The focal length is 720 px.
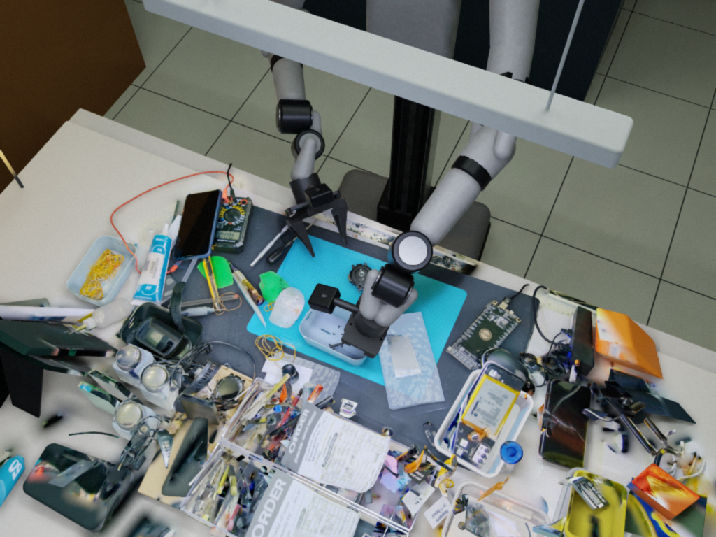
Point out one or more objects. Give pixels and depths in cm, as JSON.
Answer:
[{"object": "dark circuit board", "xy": [498, 330], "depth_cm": 132.6}, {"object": "clear organiser", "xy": [238, 486], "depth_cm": 115.3}, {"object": "opened phone", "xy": [463, 435], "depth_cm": 120.1}, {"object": "order slip", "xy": [353, 447], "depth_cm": 115.3}]

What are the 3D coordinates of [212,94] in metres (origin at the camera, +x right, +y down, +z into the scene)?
(-0.541, -0.647, 2.686)

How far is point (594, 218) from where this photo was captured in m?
2.40

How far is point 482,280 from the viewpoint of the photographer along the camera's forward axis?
138.7 centimetres

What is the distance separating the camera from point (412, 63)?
53.2 cm

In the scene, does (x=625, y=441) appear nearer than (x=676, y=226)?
Yes

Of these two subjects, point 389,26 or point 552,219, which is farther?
point 552,219

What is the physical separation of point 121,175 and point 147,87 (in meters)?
1.31

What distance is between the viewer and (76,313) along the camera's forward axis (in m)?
1.31

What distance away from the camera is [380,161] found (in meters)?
2.52

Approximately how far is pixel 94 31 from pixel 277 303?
60.94 inches

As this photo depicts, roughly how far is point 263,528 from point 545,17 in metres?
1.96

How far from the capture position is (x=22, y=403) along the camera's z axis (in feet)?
4.07

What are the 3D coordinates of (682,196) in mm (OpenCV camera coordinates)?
(1097, -242, 2445)

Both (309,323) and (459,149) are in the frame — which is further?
(459,149)

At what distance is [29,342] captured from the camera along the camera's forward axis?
1.12 meters

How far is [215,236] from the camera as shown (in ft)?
4.60

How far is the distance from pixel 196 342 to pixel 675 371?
85.5 cm
